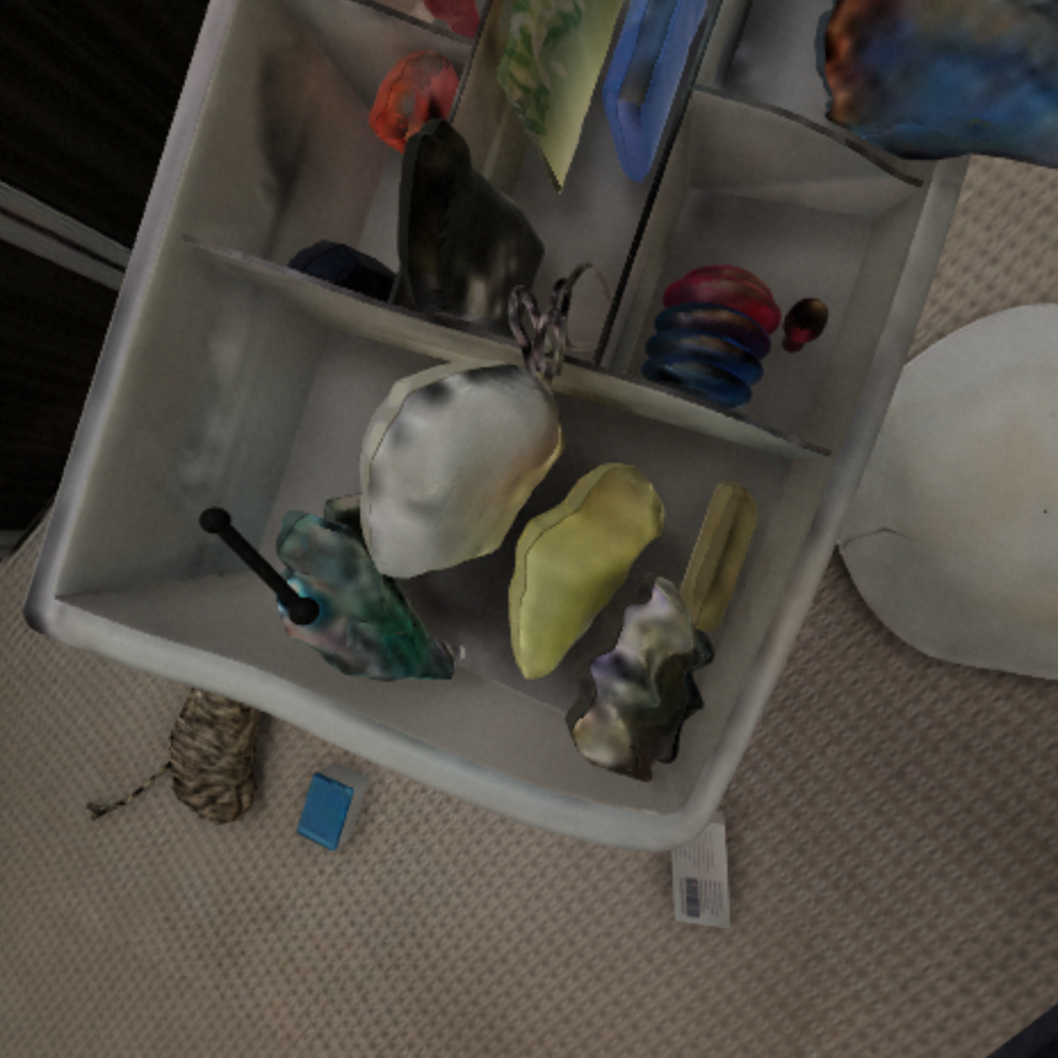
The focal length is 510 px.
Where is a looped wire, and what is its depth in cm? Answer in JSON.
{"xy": [550, 313], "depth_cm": 8.8}
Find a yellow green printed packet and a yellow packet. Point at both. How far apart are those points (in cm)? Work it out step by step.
Yellow green printed packet: pixel (559, 69), depth: about 11.6 cm
Yellow packet: pixel (598, 511), depth: about 10.2 cm
Offset in the image plane: about 10.1 cm
Depth offset = 11.6 - 10.2 = 1.4 cm
Distance = sqrt(offset in the image plane^2 + depth offset^2) = sqrt(10.1^2 + 1.4^2) = 10.2 cm
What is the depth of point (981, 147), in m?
0.093
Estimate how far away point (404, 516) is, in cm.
9.1
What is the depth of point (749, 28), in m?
0.126
